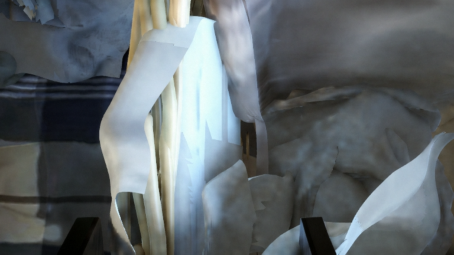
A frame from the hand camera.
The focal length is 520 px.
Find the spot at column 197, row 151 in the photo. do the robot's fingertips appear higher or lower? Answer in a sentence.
In the photo, the robot's fingertips appear lower than the spot at column 197, row 151.
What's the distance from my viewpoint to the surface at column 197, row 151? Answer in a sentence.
The surface at column 197, row 151 lies at roughly 0.222 meters from the camera.
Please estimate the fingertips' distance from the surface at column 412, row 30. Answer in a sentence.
From the end effector fingertips to the surface at column 412, row 30 it is 0.224 meters.
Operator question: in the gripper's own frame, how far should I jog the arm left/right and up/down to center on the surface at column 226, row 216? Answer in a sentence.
To line the gripper up with the surface at column 226, row 216 in its own frame, it should move 0.008 meters right and 0.019 meters down.
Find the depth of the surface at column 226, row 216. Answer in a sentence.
The surface at column 226, row 216 lies at roughly 0.223 meters from the camera.
